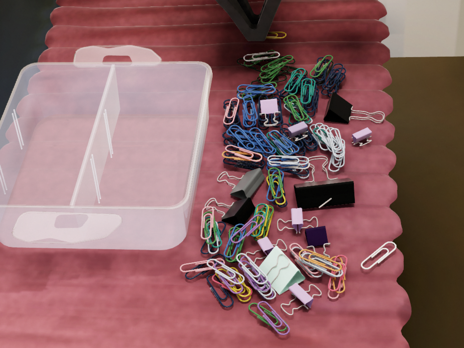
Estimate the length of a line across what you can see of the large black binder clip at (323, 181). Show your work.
Real span ≈ 3.7 cm
Endpoints: (294, 185), (347, 178)
Span in pixels = √((347 - 294)² + (185 - 178)²) = 53 px
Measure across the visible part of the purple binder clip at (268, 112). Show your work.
Real span ≈ 1.6 cm
Endpoints: (259, 113), (280, 111)
Span in pixels = √((280 - 259)² + (113 - 111)²) = 21 px
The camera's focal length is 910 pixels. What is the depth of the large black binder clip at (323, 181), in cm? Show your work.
Depth = focal length · real span / span in pixels = 910 · 3.7 / 53 = 63.5 cm
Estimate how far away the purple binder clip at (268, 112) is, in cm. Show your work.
Depth = focal length · real span / span in pixels = 910 · 1.6 / 21 = 69.3 cm
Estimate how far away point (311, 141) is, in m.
0.656
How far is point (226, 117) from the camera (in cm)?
67.1
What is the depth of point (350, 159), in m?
0.646
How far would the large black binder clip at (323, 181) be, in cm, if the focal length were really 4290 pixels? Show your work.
Depth = focal length · real span / span in pixels = 4290 · 3.7 / 53 = 299.5 cm
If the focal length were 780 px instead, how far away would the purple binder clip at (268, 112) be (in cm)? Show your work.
Depth = focal length · real span / span in pixels = 780 · 1.6 / 21 = 59.4 cm
